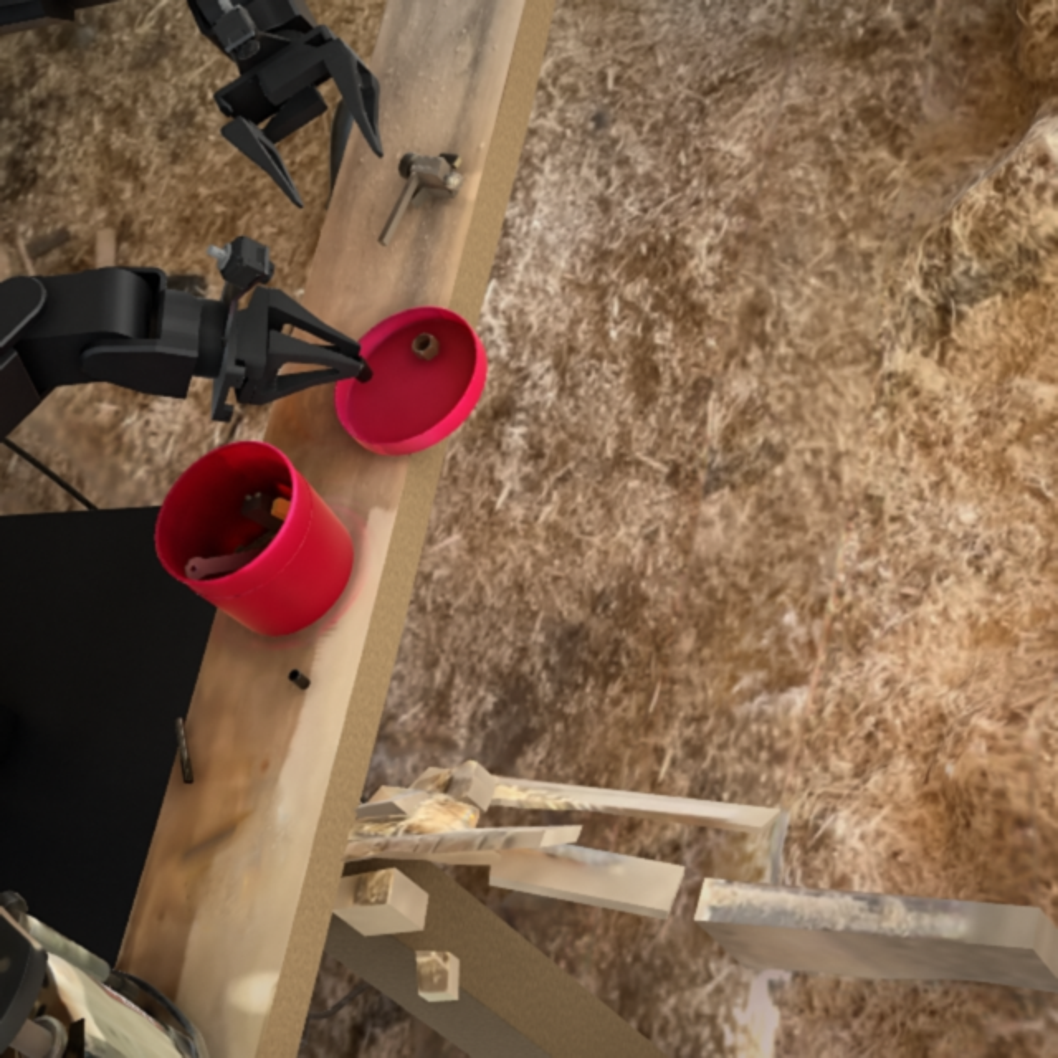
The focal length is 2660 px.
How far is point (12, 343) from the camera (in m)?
1.85
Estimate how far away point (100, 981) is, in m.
1.73
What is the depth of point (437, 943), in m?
1.96
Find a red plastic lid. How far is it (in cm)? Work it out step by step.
Location: (415, 400)
Edge pixels: (354, 437), (467, 324)
Size in pixels = √((467 - 354)² + (437 - 324)²) = 160 px
Physical size ≈ 11.9 cm
Distance from the camera = focal length × physical size / size in pixels = 2660 × 11.9 / 160 = 197.8 cm
